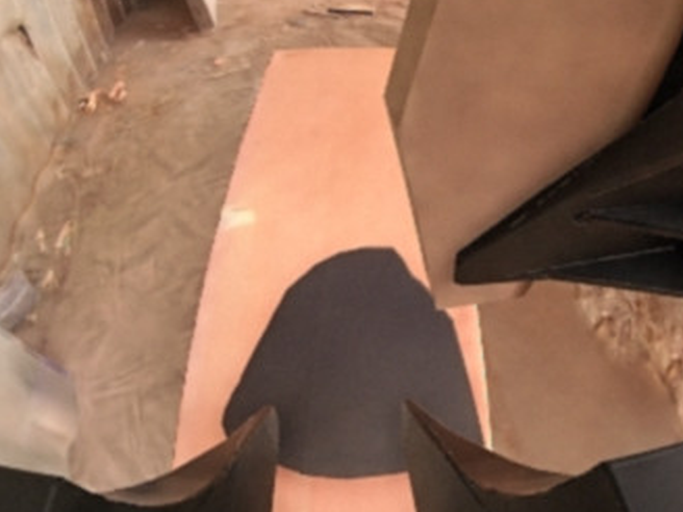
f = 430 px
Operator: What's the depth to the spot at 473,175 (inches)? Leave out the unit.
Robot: 3
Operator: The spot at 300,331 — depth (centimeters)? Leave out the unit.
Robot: 18
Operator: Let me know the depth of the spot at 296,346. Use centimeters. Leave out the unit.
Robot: 18
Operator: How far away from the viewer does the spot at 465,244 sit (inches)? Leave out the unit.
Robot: 4
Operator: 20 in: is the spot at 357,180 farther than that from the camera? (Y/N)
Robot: N
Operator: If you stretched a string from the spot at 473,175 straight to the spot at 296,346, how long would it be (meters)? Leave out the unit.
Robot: 0.12
